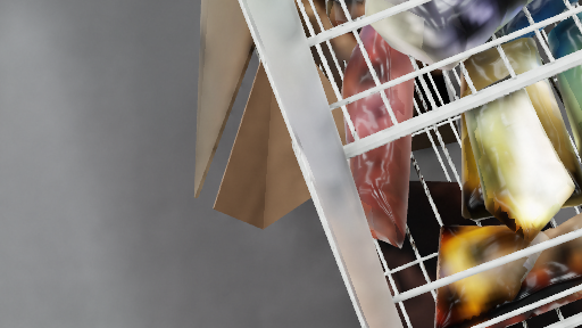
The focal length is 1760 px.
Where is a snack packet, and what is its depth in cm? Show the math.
Position in the image: (530, 177)
Edge pixels: (461, 189), (572, 147)
Span in pixels = sqrt((572 - 461)^2 + (189 - 147)^2) = 119 px
Physical span: about 7.7 cm
Distance = focal length * physical span / span in pixels = 1760 * 7.7 / 119 = 113.9 cm
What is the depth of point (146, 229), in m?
1.676
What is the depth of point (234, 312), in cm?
160.8
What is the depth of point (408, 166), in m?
1.150
